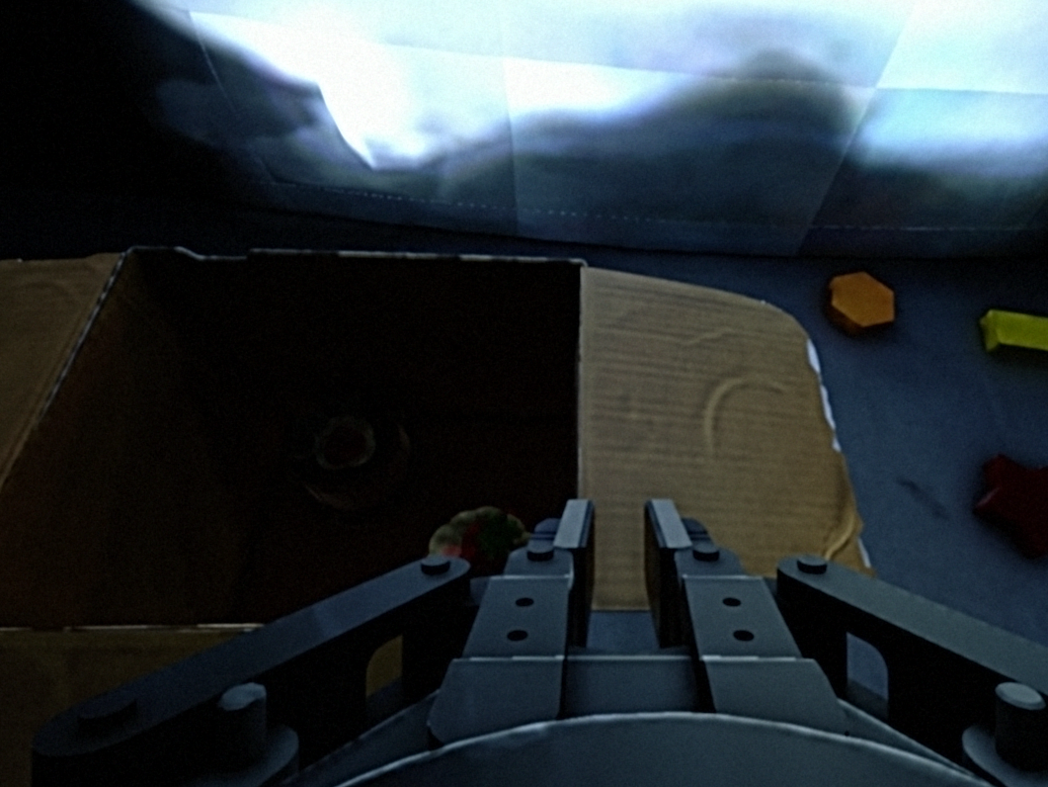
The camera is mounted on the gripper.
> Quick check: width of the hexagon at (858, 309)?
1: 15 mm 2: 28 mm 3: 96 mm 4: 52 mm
4
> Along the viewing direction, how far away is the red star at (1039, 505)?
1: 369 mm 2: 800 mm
1
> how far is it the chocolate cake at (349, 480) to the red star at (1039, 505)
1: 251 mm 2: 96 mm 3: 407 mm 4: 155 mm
3
